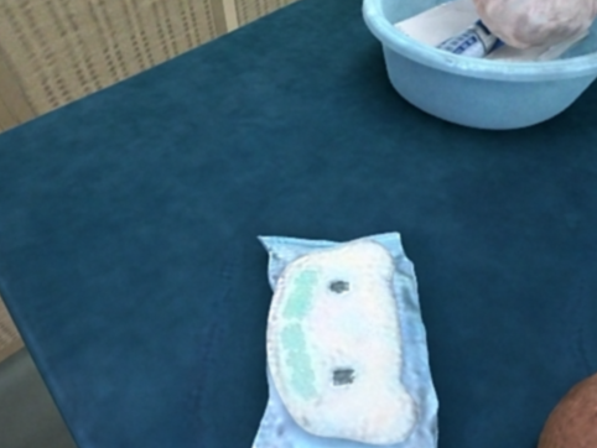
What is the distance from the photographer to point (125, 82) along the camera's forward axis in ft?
1.861

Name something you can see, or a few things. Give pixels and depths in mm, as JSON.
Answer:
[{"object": "light blue wet wipes pack", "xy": [331, 394], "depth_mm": 254}]

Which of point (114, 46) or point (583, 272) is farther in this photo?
point (114, 46)

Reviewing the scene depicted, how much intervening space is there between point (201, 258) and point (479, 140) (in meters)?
0.285

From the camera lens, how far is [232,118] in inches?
20.01

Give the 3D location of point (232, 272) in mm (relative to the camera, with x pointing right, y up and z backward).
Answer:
(-53, -39, -375)

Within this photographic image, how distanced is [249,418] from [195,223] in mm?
176

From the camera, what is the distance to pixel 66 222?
42.0 cm

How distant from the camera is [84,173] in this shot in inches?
18.18

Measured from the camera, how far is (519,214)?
400mm

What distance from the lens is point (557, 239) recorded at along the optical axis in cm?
38.1

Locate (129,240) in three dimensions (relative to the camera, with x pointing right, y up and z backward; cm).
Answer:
(-14.4, -1.4, -40.2)

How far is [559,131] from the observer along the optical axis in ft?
1.527

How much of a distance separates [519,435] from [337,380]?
0.121 metres

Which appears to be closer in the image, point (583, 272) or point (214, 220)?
point (583, 272)

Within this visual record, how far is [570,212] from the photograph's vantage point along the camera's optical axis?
399 millimetres

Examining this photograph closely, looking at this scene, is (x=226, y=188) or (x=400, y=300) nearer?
(x=400, y=300)

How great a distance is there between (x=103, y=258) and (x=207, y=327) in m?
0.117
